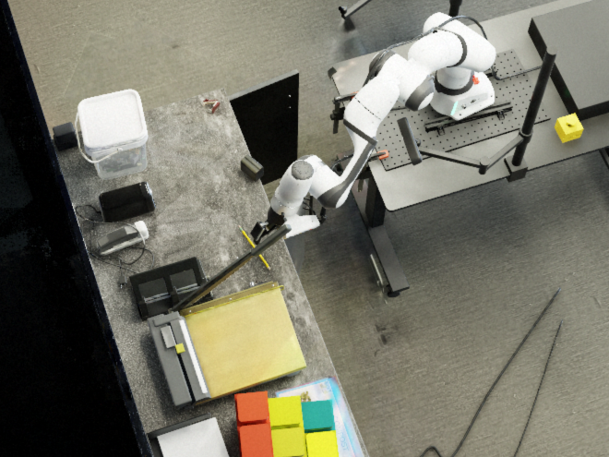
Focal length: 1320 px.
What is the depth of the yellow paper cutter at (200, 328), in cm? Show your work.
True size ≈ 42.4 cm
Endpoints: (154, 344), (284, 301)
Size in the image = √((284 - 154)² + (344 - 301)²) = 137 px
Distance from the camera = focal length · true size / size in the image = 1320 · 42.4 / 137 = 408.5 cm
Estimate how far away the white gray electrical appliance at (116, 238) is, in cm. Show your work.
True size ≈ 14.2 cm
Endpoints: (96, 247), (136, 231)
Size in the image = √((136 - 96)² + (247 - 231)²) = 43 px
Distance from the camera = focal length · true size / size in the image = 1320 · 14.2 / 43 = 435.9 cm
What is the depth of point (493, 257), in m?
5.167
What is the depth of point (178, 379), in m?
3.990
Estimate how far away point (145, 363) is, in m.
4.086
